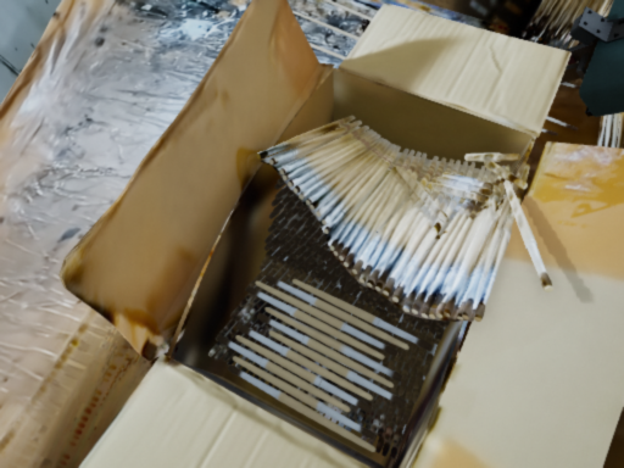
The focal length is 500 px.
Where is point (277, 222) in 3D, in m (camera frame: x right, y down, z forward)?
(-0.031, -0.010, 0.446)

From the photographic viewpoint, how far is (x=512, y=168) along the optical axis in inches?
17.18

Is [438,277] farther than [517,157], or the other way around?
[517,157]

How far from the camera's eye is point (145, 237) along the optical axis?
1.113 ft

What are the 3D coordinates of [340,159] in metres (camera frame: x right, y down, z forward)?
(0.026, -0.068, 0.452)

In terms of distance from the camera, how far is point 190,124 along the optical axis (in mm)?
350

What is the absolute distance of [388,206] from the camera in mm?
428

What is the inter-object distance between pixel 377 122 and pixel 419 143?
0.047m

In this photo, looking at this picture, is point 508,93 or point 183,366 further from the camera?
point 508,93

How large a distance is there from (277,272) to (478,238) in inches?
7.38

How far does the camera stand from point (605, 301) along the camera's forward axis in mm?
312

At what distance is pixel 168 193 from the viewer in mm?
347

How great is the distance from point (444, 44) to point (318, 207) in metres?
0.194

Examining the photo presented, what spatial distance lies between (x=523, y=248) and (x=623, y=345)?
0.091m

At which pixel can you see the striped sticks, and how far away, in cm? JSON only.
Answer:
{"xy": [344, 351], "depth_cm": 41.4}

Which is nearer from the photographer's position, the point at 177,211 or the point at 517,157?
the point at 177,211

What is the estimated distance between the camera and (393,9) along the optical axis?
486mm

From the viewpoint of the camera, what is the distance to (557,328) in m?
0.319
